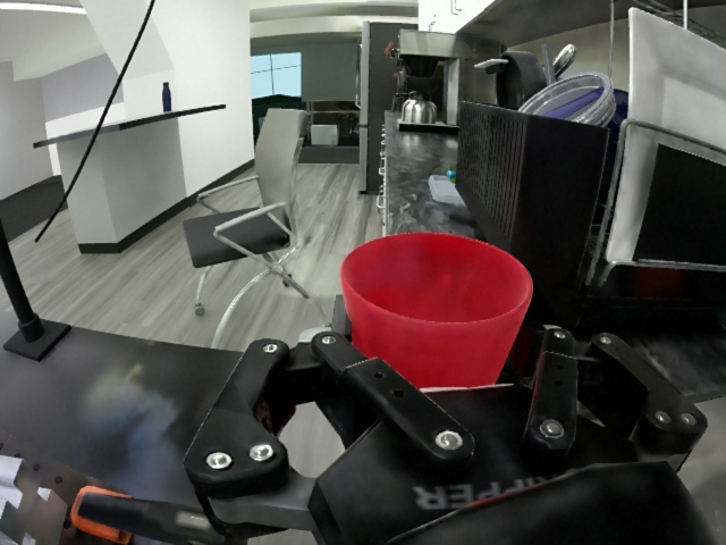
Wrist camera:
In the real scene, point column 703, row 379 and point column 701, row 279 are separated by 20 centimeters, point to point.
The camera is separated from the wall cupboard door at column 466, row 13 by 106 centimeters.
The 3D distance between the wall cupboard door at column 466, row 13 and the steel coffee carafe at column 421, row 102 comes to 45 centimeters.
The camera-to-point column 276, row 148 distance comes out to 145 centimeters.
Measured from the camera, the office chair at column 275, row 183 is 152 centimeters away.
